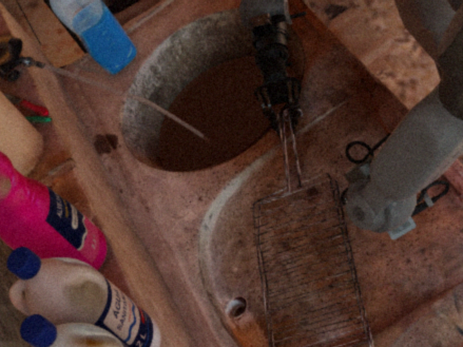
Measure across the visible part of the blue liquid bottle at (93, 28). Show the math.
True size ≈ 9.3 cm
Edge pixels: (80, 40), (111, 13)
Apparent size = √((111 − 80)² + (40 − 13)²) = 41 px
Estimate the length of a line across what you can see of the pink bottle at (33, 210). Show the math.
True size ≈ 10.8 cm
Edge pixels: (7, 245), (50, 188)
Apparent size = √((50 − 7)² + (245 − 188)²) = 71 px
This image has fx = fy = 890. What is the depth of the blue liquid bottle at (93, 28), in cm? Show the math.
Distance from the camera = focal length × true size ÷ apparent size = 890 × 9.3 ÷ 41 = 201.9 cm
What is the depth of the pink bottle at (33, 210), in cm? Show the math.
Distance from the camera = focal length × true size ÷ apparent size = 890 × 10.8 ÷ 71 = 135.4 cm
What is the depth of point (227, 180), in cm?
176.9
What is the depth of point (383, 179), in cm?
117.4
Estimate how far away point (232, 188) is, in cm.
177.4
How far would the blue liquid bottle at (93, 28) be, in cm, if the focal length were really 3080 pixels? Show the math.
Distance from the camera = focal length × true size ÷ apparent size = 3080 × 9.3 ÷ 41 = 698.6 cm
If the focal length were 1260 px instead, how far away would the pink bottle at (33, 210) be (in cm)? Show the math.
Distance from the camera = focal length × true size ÷ apparent size = 1260 × 10.8 ÷ 71 = 191.7 cm
